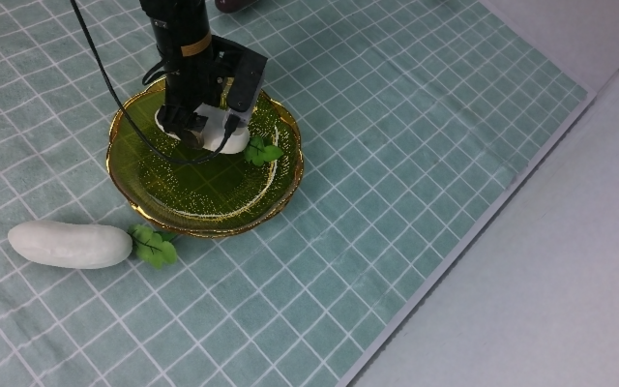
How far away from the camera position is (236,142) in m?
0.583

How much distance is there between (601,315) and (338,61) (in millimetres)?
628

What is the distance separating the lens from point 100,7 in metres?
0.694

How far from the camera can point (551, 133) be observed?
32.84 inches

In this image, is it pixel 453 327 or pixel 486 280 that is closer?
pixel 453 327

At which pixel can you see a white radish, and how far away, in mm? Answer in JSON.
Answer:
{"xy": [80, 247], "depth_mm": 476}

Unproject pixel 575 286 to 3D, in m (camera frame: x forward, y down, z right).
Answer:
(0.286, 0.060, 0.172)

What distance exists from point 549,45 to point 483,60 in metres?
0.256

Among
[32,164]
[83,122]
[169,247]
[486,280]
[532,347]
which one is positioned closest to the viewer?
[532,347]

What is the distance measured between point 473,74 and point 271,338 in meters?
0.631

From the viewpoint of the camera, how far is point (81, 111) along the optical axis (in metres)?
0.602

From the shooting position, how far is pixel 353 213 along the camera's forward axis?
0.643 meters

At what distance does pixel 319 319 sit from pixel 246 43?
1.509 feet

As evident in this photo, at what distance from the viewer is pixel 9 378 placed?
1.475 ft

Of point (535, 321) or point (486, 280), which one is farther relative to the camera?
point (486, 280)

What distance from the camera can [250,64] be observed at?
0.484 meters

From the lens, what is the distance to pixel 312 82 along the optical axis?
739 millimetres

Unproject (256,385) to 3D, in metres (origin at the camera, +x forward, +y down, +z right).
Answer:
(0.505, 0.220, -0.060)
